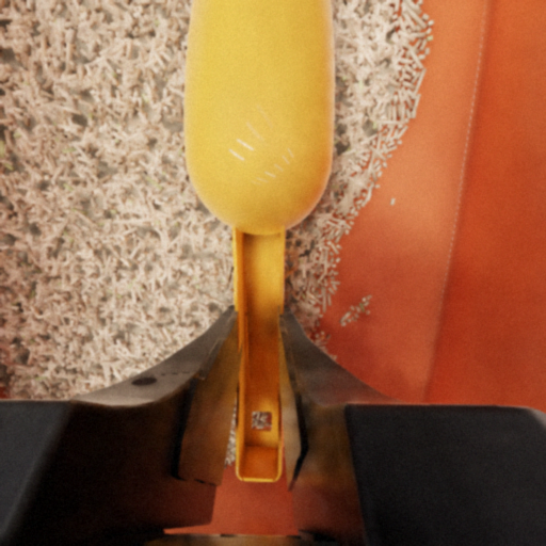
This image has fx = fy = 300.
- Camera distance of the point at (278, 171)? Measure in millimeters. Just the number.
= 92
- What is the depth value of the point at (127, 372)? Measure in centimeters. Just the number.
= 15.5
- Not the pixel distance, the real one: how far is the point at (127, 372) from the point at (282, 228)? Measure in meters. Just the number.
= 0.109
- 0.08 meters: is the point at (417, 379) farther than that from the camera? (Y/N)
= Y
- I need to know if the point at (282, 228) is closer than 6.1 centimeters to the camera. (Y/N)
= N
